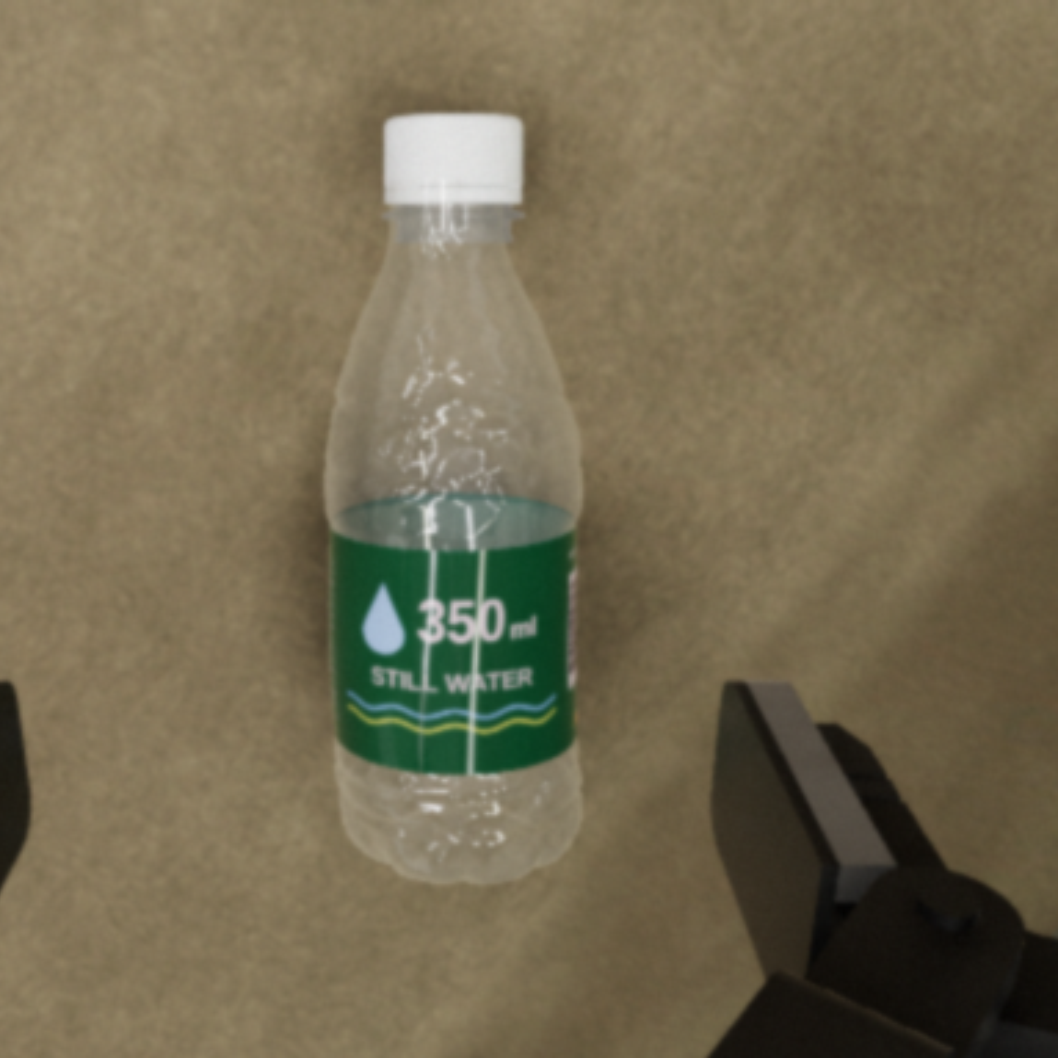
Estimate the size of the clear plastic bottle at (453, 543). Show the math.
Physical size ≈ 15.6 cm
Endpoints: (453, 180), (453, 881)
Size in pixels = 881 − 180 = 701 px
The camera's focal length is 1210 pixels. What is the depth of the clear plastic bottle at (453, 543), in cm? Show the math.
Depth = focal length × physical size / size in pixels = 1210 × 15.6 / 701 = 26.9 cm
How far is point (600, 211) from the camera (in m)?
0.302
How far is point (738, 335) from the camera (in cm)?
31.5
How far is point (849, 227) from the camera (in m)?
0.312
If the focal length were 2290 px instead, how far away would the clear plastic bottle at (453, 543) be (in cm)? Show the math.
Depth = focal length × physical size / size in pixels = 2290 × 15.6 / 701 = 51.0 cm
